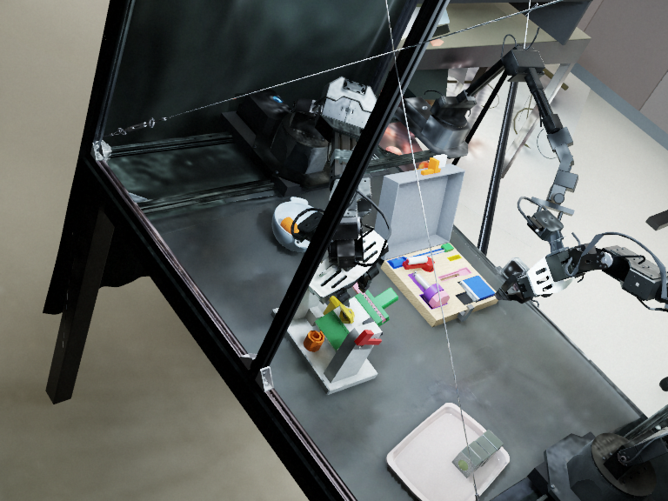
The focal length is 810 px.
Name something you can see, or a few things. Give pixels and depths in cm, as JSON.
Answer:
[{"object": "slicer", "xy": [346, 353], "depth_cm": 137.1}, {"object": "crank", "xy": [410, 263], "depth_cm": 169.8}]

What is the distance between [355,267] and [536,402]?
51.7 cm

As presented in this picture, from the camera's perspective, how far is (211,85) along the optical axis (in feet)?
5.808

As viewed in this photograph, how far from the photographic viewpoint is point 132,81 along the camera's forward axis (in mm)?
1581

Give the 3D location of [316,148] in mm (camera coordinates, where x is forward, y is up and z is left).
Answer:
(1759, 222, 39)

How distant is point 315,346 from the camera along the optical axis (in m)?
1.441

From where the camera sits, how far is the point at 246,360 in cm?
135.8

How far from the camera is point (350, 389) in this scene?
1441 millimetres

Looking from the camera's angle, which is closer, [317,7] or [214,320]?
[214,320]

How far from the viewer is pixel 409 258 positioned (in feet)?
5.575

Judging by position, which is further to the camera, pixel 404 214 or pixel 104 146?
pixel 404 214

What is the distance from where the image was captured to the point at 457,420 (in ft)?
4.841

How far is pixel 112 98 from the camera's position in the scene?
158.2cm

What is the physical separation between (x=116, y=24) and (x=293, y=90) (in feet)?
1.996

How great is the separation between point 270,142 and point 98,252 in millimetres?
453

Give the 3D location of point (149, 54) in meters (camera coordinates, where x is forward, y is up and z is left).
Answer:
(1.555, 0.377, 0.356)

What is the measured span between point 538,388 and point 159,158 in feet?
3.023

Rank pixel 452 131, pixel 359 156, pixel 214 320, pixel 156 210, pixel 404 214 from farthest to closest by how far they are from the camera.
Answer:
pixel 452 131, pixel 404 214, pixel 156 210, pixel 214 320, pixel 359 156
